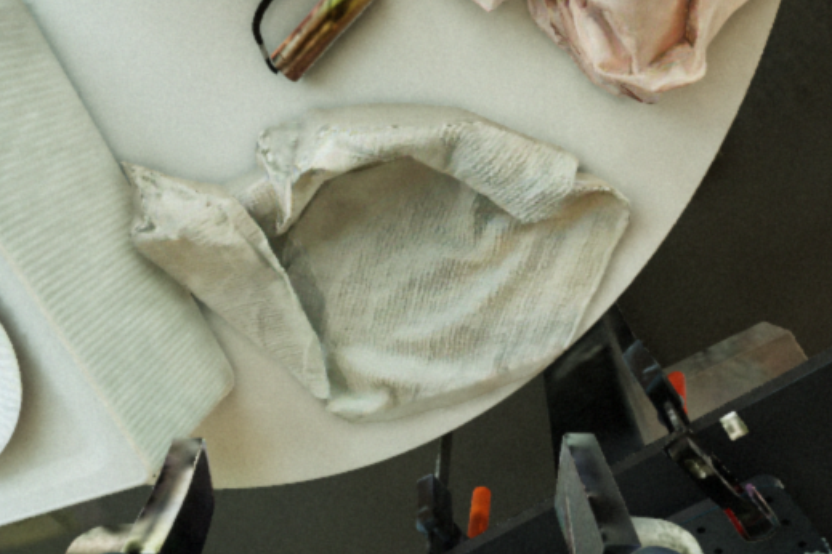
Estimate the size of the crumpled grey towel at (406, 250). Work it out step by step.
True span ≈ 35.3 cm
Edges: (204, 302), (622, 195)
Span in pixels = √((622 − 204)² + (302 − 195)²) = 431 px
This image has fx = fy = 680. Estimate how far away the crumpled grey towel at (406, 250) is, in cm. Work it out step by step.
Depth = focal length × true span ÷ span in pixels = 680 × 35.3 ÷ 431 = 55.7 cm
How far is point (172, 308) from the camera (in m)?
0.59
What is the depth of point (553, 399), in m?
0.81
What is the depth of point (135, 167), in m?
0.55
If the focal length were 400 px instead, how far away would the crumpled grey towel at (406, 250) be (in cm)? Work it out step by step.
Depth = focal length × true span ÷ span in pixels = 400 × 35.3 ÷ 431 = 32.8 cm
